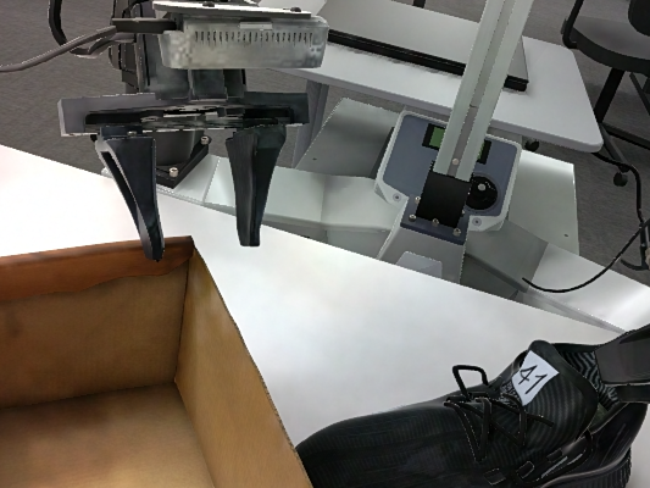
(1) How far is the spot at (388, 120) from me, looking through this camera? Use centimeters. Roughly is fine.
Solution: 115
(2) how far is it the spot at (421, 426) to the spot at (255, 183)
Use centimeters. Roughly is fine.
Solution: 19
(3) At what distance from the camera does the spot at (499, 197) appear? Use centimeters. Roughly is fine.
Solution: 85
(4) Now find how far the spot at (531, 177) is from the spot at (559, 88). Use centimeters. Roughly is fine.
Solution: 14
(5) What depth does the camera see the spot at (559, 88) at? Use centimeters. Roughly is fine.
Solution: 103
